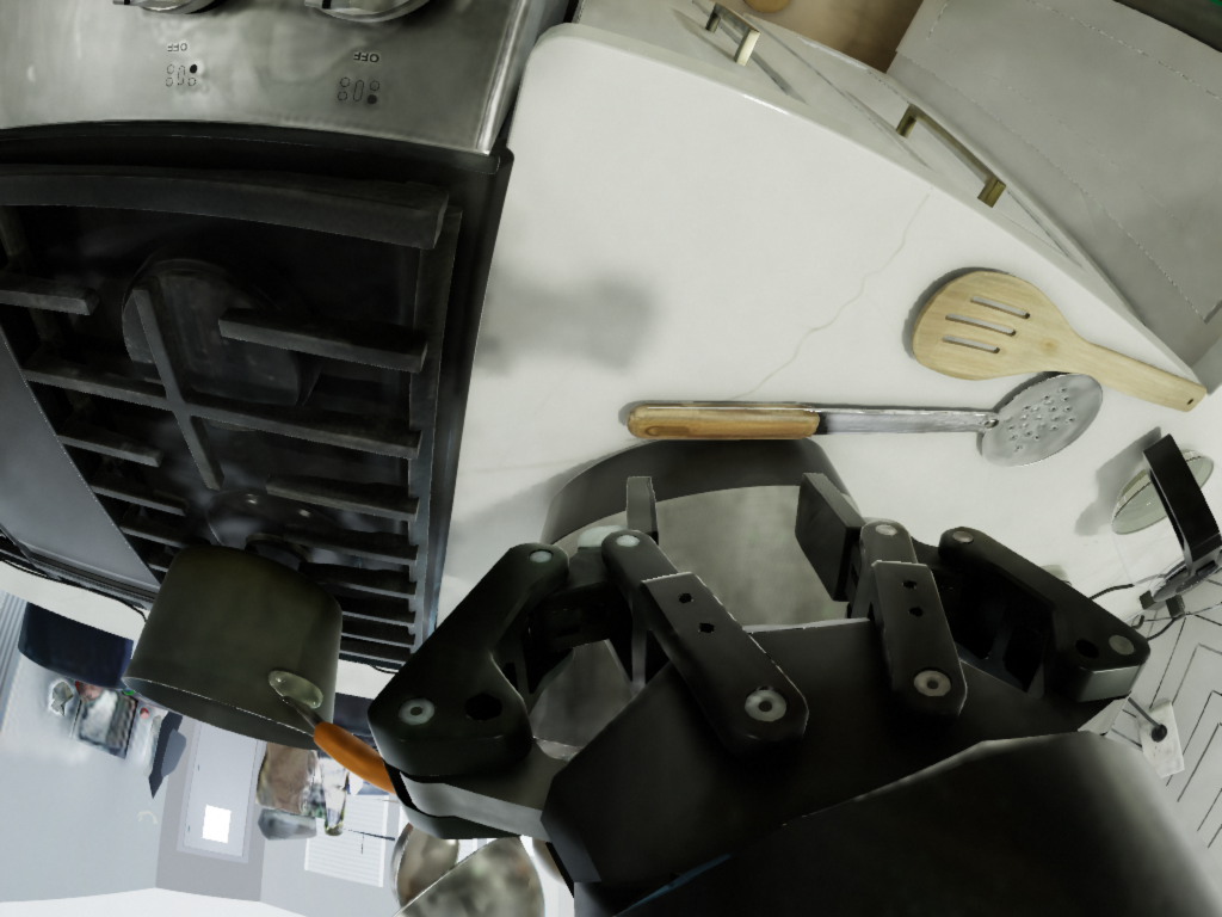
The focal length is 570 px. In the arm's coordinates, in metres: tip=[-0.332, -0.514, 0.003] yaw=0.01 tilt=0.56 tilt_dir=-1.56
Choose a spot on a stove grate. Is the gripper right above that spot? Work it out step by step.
Stove grate: pixel (375, 220)
Where the gripper would land: (689, 299)
Gap right in the image ≈ -0.107 m
Gap up in the image ≈ 0.062 m
Image right, in the arm's axes = (cos(yaw), sin(yaw)) = (cos(0.01), sin(0.01)) = (1.000, 0.010)
Image up, in the arm's axes = (-sin(yaw), cos(yaw)) = (-0.010, 1.000)
Move = gap right × image right + gap up × image up = -0.107 × (1.000, 0.010) + 0.062 × (-0.010, 1.000) = (-0.108, 0.061) m
Goal = tip + move = (-0.332, -0.514) + (-0.108, 0.061) = (-0.440, -0.453) m
Distance to move = √((-0.108)² + 0.061²) = 0.124 m
Lined up (within 0.02 m)? 0.124 ≥ 0.02, so no
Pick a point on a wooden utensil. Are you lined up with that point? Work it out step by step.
Wooden utensil: pixel (1032, 334)
Where the gripper would land: (689, 299)
Gap right in the image ≈ 0.183 m
Gap up in the image ≈ -0.007 m
Image right, in the arm's axes = (cos(yaw), sin(yaw)) = (cos(0.01), sin(0.01)) = (1.000, 0.010)
Image up, in the arm's axes = (-sin(yaw), cos(yaw)) = (-0.010, 1.000)
Move = gap right × image right + gap up × image up = 0.183 × (1.000, 0.010) + (-0.007) × (-0.010, 1.000) = (0.183, -0.005) m
Goal = tip + move = (-0.332, -0.514) + (0.183, -0.005) = (-0.149, -0.519) m
Distance to move = √(0.183² + (-0.005)²) = 0.183 m
Lined up (within 0.02 m)? 0.183 ≥ 0.02, so no
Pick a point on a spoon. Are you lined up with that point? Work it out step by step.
Spoon: pixel (766, 428)
Where the gripper would land: (689, 299)
Gap right in the image ≈ 0.043 m
Gap up in the image ≈ -0.068 m
Image right, in the arm's axes = (cos(yaw), sin(yaw)) = (cos(0.01), sin(0.01)) = (1.000, 0.010)
Image up, in the arm's axes = (-sin(yaw), cos(yaw)) = (-0.010, 1.000)
Move = gap right × image right + gap up × image up = 0.043 × (1.000, 0.010) + (-0.068) × (-0.010, 1.000) = (0.044, -0.068) m
Goal = tip + move = (-0.332, -0.514) + (0.044, -0.068) = (-0.288, -0.582) m
Distance to move = √(0.044² + (-0.068)²) = 0.081 m
Lined up (within 0.02 m)? 0.081 ≥ 0.02, so no
